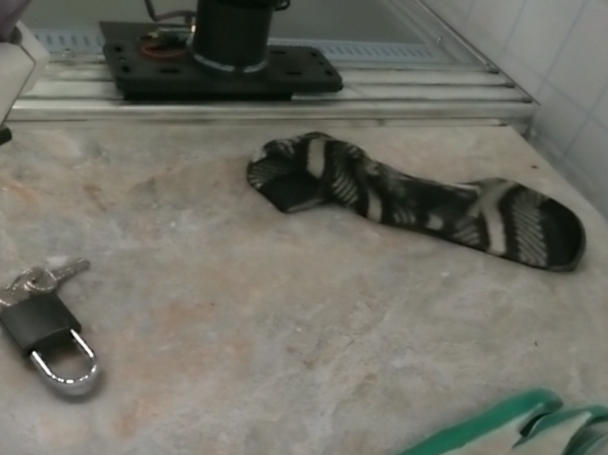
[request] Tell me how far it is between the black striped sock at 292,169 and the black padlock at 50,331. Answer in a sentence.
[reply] The real-world distance between the black striped sock at 292,169 and the black padlock at 50,331 is approximately 215 mm.
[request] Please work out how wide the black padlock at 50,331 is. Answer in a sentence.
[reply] The real width of the black padlock at 50,331 is roughly 30 mm.
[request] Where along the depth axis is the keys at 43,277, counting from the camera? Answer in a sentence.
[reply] The range from the camera to the keys at 43,277 is 368 mm.
